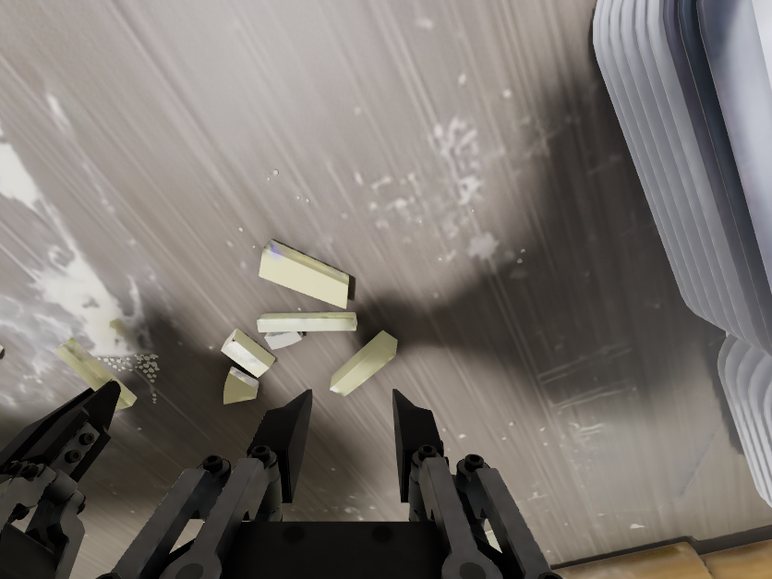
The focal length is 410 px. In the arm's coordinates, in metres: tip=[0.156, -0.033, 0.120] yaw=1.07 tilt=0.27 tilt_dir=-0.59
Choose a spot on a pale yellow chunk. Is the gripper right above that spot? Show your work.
Pale yellow chunk: at (248, 386)
Spot straight below the gripper: (357, 318)
Offset right in the image ≈ -0.069 m
Offset up in the image ≈ -0.047 m
Image right, in the arm's axes = (cos(yaw), sin(yaw)) = (cos(1.07), sin(1.07)) = (0.480, 0.877)
Image up, in the arm's axes = (-sin(yaw), cos(yaw)) = (-0.877, 0.480)
Move = offset right · image right + offset up · image up = -0.069 · (0.480, 0.877) + (-0.047) · (-0.877, 0.480) = (0.008, -0.083) m
Target = tip + move = (0.156, -0.033) + (0.008, -0.083) = (0.164, -0.116) m
Length of the move = √(0.008² + (-0.083)²) = 0.083 m
Lined up (within 0.02 m)? 0.083 ≥ 0.02, so no
